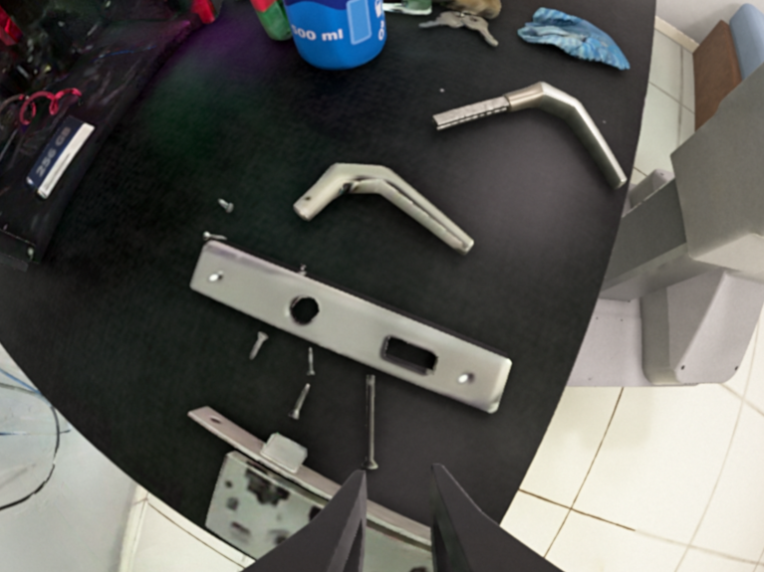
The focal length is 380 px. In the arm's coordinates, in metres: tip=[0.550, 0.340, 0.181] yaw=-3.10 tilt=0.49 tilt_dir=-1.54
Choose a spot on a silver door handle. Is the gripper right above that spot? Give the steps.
Silver door handle: at (581, 121)
Where the gripper would land: (398, 438)
Gap right in the image ≈ 0.116 m
Gap up in the image ≈ 0.195 m
Image right, in the arm's axes = (cos(yaw), sin(yaw)) = (cos(-3.10), sin(-3.10)) = (-0.999, -0.042)
Image up, in the arm's axes = (-sin(yaw), cos(yaw)) = (0.042, -0.999)
Move = gap right * image right + gap up * image up = 0.116 * (-0.999, -0.042) + 0.195 * (0.042, -0.999) = (-0.108, -0.200) m
Goal = tip + move = (0.550, 0.340) + (-0.108, -0.200) = (0.442, 0.140) m
Distance to move = sqrt((-0.108)^2 + (-0.200)^2) = 0.227 m
Lined up (within 0.02 m)? 0.227 >= 0.02, so no
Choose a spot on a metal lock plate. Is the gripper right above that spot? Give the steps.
Metal lock plate: at (464, 360)
Where the gripper would land: (398, 438)
Gap right in the image ≈ 0.034 m
Gap up in the image ≈ 0.041 m
Image right, in the arm's axes = (cos(yaw), sin(yaw)) = (cos(-3.10), sin(-3.10)) = (-0.999, -0.042)
Image up, in the arm's axes = (-sin(yaw), cos(yaw)) = (0.042, -0.999)
Move = gap right * image right + gap up * image up = 0.034 * (-0.999, -0.042) + 0.041 * (0.042, -0.999) = (-0.032, -0.042) m
Goal = tip + move = (0.550, 0.340) + (-0.032, -0.042) = (0.518, 0.298) m
Distance to move = sqrt((-0.032)^2 + (-0.042)^2) = 0.053 m
Lined up (within 0.02 m)? 0.053 >= 0.02, so no
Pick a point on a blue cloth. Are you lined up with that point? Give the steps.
Blue cloth: at (565, 34)
Where the gripper would land: (398, 438)
Gap right in the image ≈ 0.129 m
Gap up in the image ≈ 0.303 m
Image right, in the arm's axes = (cos(yaw), sin(yaw)) = (cos(-3.10), sin(-3.10)) = (-0.999, -0.042)
Image up, in the arm's axes = (-sin(yaw), cos(yaw)) = (0.042, -0.999)
Move = gap right * image right + gap up * image up = 0.129 * (-0.999, -0.042) + 0.303 * (0.042, -0.999) = (-0.116, -0.308) m
Goal = tip + move = (0.550, 0.340) + (-0.116, -0.308) = (0.434, 0.032) m
Distance to move = sqrt((-0.116)^2 + (-0.308)^2) = 0.329 m
Lined up (within 0.02 m)? 0.329 >= 0.02, so no
